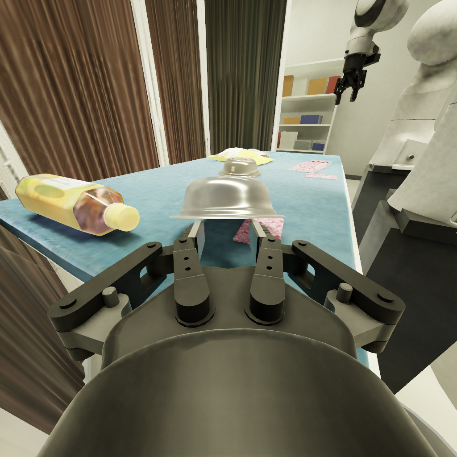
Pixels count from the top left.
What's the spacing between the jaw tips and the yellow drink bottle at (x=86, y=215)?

167 millimeters

